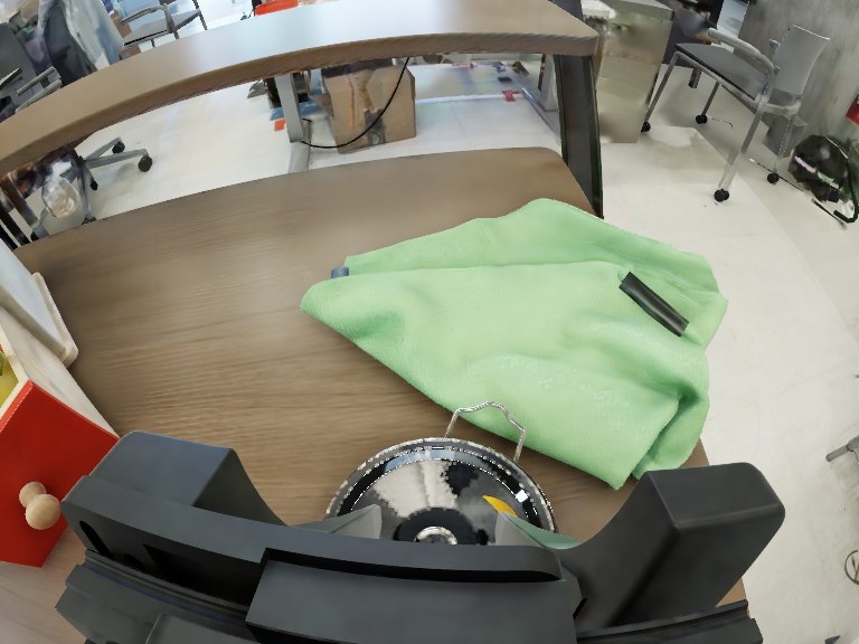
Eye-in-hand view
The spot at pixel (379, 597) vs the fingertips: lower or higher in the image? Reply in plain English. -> The spot at pixel (379, 597) is lower in the image.
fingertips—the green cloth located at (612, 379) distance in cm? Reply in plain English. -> 12.6 centimetres.
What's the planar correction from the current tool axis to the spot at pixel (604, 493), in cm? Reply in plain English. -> To center the spot at pixel (604, 493) on the tool axis, the gripper moves 8.5 centimetres right and 3.4 centimetres down.
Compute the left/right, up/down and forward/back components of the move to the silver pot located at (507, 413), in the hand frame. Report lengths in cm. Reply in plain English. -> I'd say 3.0 centimetres right, 0.7 centimetres up and 5.9 centimetres forward.
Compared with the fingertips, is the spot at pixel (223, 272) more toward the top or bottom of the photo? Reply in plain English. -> The spot at pixel (223, 272) is closer to the top edge than the fingertips.
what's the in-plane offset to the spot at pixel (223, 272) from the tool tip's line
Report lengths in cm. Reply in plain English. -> It needs 16.7 centimetres left and 4.2 centimetres up.
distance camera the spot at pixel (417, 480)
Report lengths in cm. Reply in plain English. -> 17.4 centimetres from the camera.
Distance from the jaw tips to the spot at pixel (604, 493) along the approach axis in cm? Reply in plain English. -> 4.2 centimetres forward.
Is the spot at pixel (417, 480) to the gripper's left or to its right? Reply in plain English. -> Confirmed: left.
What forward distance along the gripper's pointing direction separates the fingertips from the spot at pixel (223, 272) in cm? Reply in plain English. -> 16.3 centimetres more.
